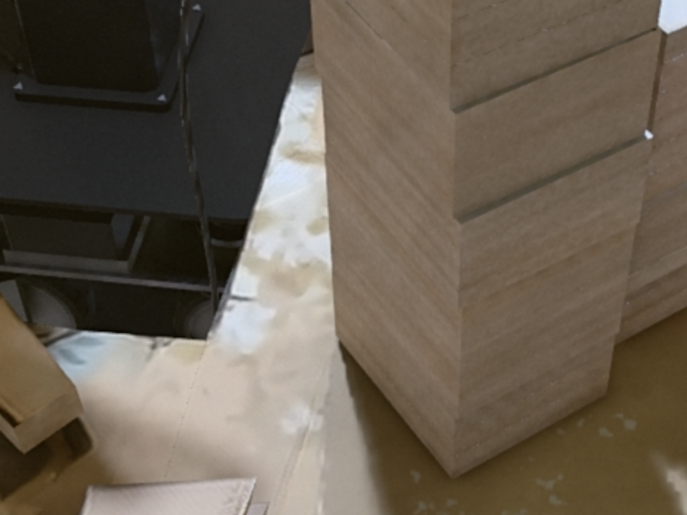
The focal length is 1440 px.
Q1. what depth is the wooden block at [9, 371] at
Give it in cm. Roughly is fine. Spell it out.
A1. seventy-seven centimetres

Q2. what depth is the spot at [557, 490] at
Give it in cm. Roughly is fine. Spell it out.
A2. seventy-six centimetres

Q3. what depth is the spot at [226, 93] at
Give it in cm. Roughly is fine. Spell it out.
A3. one hundred fifty-six centimetres

